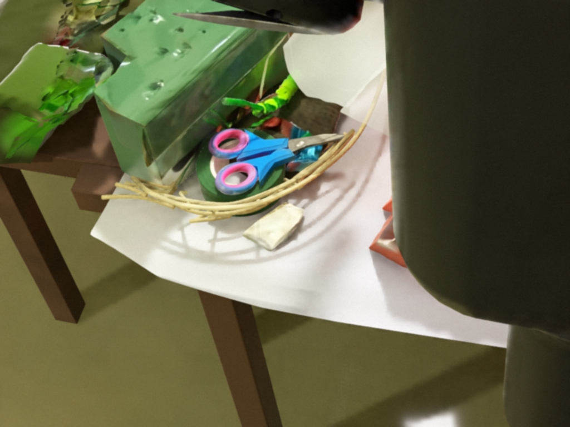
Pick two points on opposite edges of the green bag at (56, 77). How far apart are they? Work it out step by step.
Actual size ≈ 8.0 cm
Edge pixels: (23, 115), (81, 50)
Size in the image = √((81 - 23)² + (115 - 50)²) = 87 px
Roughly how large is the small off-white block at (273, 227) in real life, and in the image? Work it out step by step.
Actual size ≈ 5.1 cm
Edge pixels: (255, 243), (298, 207)
Size in the image = √((298 - 255)² + (243 - 207)²) = 56 px
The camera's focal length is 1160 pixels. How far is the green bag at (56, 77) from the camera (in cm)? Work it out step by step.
Depth = focal length · actual size / size in the image = 1160 · 8.0 / 87 = 106.7 cm
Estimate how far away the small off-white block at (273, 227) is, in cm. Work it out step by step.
Depth = focal length · actual size / size in the image = 1160 · 5.1 / 56 = 105.6 cm
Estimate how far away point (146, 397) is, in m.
1.603
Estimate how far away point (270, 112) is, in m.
1.097
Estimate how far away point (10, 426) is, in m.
1.600
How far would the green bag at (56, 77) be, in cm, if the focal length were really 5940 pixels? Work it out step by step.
Depth = focal length · actual size / size in the image = 5940 · 8.0 / 87 = 546.2 cm
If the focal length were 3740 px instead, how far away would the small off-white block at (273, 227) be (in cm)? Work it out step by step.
Depth = focal length · actual size / size in the image = 3740 · 5.1 / 56 = 340.6 cm
